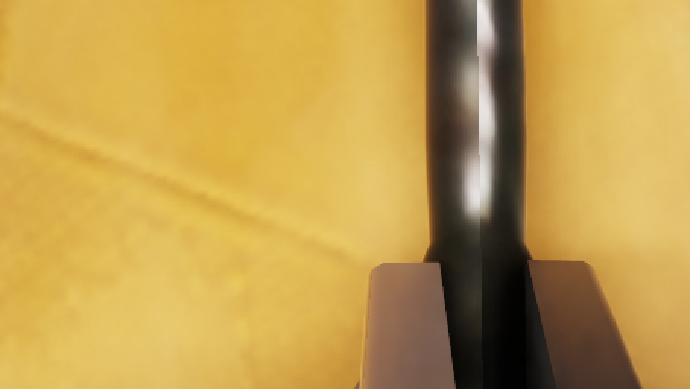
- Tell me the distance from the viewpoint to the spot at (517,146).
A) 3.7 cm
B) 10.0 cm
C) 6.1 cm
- B
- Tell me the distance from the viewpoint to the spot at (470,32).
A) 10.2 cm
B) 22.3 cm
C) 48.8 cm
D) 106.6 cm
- A
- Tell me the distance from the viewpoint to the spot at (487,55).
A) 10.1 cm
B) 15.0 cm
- A
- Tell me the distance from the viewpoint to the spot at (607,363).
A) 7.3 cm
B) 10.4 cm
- A
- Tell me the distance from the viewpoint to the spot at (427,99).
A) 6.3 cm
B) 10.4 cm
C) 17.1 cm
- B
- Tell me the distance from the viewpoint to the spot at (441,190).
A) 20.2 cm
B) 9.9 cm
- B
